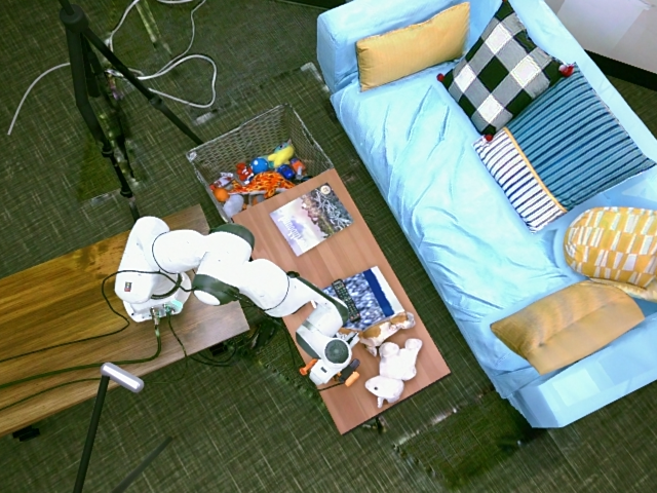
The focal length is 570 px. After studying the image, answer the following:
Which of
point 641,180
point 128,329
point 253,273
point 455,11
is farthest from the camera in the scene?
point 455,11

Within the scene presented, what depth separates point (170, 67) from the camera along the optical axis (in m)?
2.885

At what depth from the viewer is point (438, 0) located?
2.247m

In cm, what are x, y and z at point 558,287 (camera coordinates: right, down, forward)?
(88.0, 15.5, 212.7)

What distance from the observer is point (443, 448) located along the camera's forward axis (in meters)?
2.354

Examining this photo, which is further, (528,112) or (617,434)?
(617,434)

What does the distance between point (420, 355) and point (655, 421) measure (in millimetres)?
1213

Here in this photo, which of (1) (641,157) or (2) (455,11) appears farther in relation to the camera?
(2) (455,11)

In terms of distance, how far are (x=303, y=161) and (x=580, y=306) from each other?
1.393 metres

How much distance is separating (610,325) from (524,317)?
0.937 ft

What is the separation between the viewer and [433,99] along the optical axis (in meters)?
2.373

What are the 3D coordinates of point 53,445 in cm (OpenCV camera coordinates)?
(-111.4, 80.7, 233.7)

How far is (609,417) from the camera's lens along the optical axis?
7.881 ft

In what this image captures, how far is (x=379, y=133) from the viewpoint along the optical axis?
2317 millimetres

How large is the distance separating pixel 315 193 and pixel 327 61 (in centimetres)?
58.7

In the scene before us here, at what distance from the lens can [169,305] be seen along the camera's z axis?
6.248 ft

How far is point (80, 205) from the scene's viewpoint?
104.64 inches
